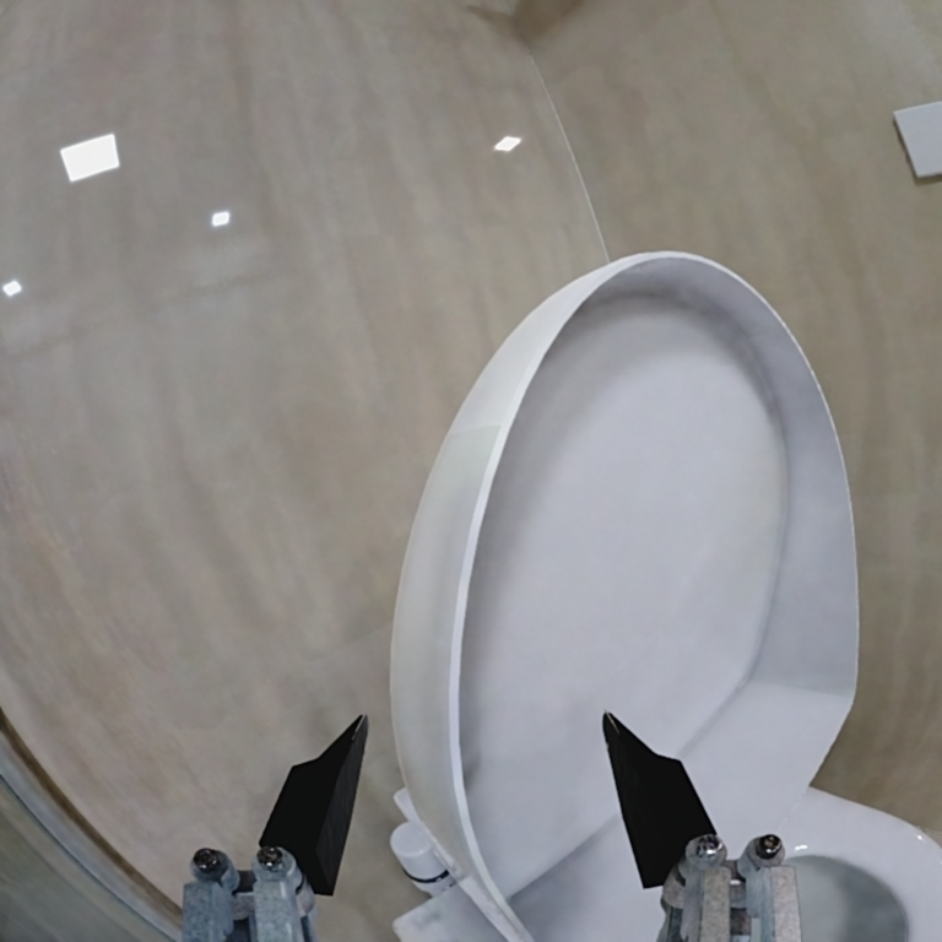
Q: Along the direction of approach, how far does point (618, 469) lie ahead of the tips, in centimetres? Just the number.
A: 11.5
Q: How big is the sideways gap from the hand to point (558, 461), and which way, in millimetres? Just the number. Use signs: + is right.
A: +36
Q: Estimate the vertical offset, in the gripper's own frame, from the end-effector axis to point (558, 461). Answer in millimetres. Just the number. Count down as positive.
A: -67
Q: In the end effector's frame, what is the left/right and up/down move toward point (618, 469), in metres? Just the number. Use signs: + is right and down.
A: +0.073, -0.060
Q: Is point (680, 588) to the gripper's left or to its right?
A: right
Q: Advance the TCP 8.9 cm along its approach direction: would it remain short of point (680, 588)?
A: yes
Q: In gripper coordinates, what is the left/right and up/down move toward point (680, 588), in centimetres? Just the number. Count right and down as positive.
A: +13.6, +2.7
